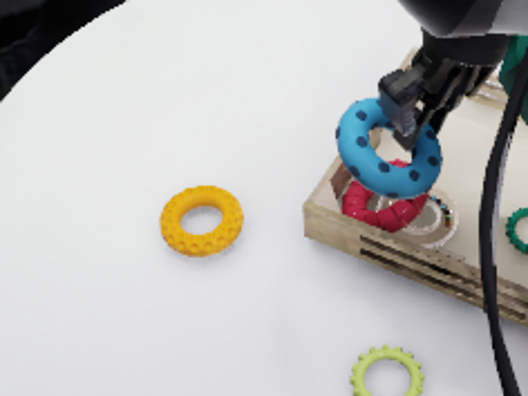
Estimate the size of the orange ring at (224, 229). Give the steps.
True span ≈ 8.7 cm
Edge pixels: (158, 221), (243, 221)
Span in pixels = 243 - 158 = 85 px
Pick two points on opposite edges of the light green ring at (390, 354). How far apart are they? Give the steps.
True span ≈ 6.2 cm
Edge pixels: (353, 374), (422, 386)
Span in pixels = √((422 - 353)² + (386 - 374)²) = 70 px
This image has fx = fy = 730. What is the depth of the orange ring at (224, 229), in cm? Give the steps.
Distance from the camera = focal length × true span / span in pixels = 730 × 8.7 / 85 = 74.7 cm
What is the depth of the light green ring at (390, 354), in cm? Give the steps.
Distance from the camera = focal length × true span / span in pixels = 730 × 6.2 / 70 = 64.7 cm
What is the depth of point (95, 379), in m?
0.65
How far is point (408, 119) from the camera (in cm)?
54.5
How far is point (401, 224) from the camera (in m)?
0.70
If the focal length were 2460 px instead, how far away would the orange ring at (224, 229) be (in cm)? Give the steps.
Distance from the camera = focal length × true span / span in pixels = 2460 × 8.7 / 85 = 251.8 cm
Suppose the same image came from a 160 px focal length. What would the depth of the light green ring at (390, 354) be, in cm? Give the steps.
Distance from the camera = focal length × true span / span in pixels = 160 × 6.2 / 70 = 14.2 cm
